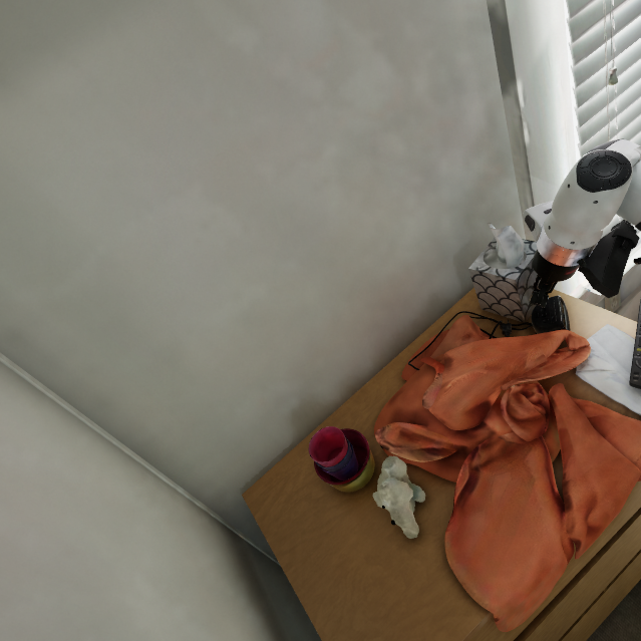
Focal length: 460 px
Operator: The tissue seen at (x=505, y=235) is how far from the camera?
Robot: Approximately 0.886 metres
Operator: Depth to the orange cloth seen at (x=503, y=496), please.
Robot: Approximately 0.757 metres
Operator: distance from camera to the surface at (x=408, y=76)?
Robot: Approximately 0.825 metres
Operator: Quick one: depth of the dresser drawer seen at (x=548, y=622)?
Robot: Approximately 0.884 metres
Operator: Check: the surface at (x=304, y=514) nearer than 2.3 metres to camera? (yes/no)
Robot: Yes
